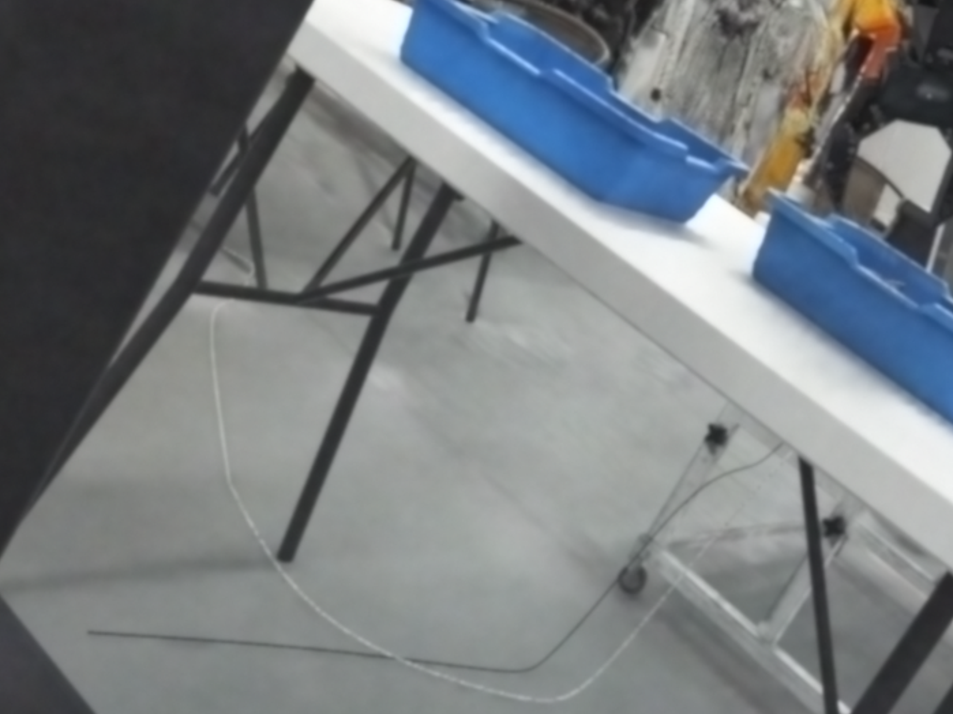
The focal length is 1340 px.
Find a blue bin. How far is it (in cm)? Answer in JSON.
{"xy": [544, 101], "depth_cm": 117.0}
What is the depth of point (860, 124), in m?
1.161
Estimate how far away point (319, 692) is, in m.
1.660
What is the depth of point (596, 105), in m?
1.128
